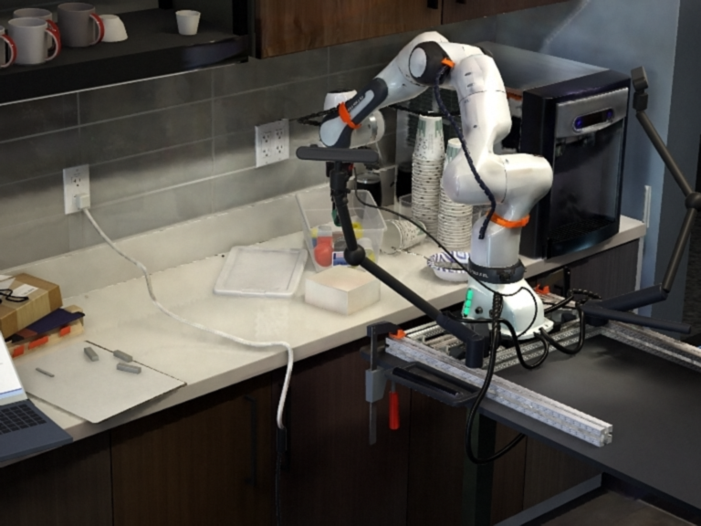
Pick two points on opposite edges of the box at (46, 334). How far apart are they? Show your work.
True span ≈ 6.7 cm
Endpoints: (41, 318), (51, 345)
Span in the image = √((51 − 41)² + (345 − 318)²) = 29 px
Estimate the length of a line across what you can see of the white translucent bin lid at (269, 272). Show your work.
True span ≈ 20.6 cm
Endpoints: (221, 270), (301, 274)
Span in the image = √((301 − 221)² + (274 − 270)²) = 80 px
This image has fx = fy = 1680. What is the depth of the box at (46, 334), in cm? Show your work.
Distance from the camera = focal length × true span / span in the image = 1680 × 6.7 / 29 = 388.1 cm
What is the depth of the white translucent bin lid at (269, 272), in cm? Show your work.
Distance from the camera = focal length × true span / span in the image = 1680 × 20.6 / 80 = 432.6 cm
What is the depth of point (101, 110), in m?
4.050
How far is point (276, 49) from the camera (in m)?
3.918
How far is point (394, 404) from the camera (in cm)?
386.1
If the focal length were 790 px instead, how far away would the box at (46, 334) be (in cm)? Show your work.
Distance from the camera = focal length × true span / span in the image = 790 × 6.7 / 29 = 182.5 cm
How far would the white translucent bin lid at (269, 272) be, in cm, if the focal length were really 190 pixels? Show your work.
Distance from the camera = focal length × true span / span in the image = 190 × 20.6 / 80 = 48.9 cm
